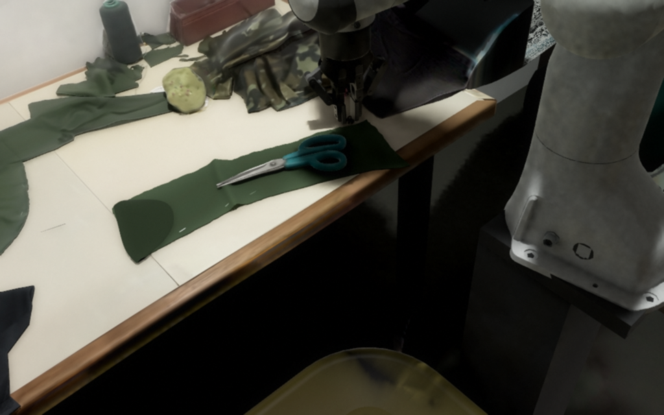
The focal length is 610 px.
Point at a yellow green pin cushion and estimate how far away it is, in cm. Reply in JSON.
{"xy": [184, 82], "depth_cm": 103.0}
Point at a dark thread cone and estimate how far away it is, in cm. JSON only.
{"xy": [123, 38], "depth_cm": 112.6}
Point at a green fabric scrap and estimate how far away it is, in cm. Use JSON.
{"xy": [168, 40], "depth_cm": 121.2}
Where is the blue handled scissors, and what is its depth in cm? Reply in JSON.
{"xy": [305, 158], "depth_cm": 90.0}
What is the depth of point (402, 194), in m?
1.157
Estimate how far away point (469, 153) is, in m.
2.102
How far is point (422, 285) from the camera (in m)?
1.341
